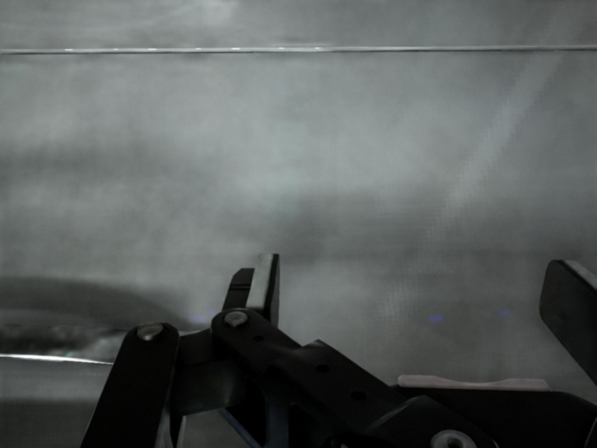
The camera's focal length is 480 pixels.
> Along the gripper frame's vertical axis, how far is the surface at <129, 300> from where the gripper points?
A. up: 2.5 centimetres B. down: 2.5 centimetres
B. down: 2.5 centimetres
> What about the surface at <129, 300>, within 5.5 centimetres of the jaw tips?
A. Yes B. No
B. No
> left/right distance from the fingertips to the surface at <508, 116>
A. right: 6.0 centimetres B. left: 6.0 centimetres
A. right: 6.0 centimetres
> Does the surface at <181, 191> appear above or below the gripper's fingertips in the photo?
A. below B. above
B. above
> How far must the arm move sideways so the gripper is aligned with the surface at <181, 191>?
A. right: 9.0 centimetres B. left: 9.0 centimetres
B. left: 9.0 centimetres
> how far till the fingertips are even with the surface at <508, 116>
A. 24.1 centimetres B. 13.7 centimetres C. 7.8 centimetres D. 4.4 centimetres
C. 7.8 centimetres
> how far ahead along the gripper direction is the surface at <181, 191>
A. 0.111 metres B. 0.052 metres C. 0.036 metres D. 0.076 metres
B. 0.052 metres
